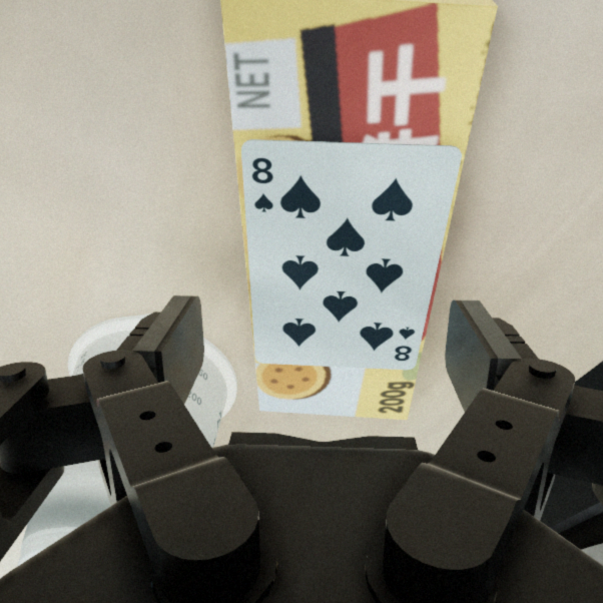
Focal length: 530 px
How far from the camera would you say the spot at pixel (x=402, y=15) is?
about 118 millimetres
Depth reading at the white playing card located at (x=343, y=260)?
about 162 millimetres
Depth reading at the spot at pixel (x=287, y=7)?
about 118 millimetres
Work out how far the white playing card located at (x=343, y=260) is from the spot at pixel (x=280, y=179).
about 33 millimetres
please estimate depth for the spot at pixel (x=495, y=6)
about 117 millimetres
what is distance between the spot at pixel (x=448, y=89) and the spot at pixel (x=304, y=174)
about 41 millimetres
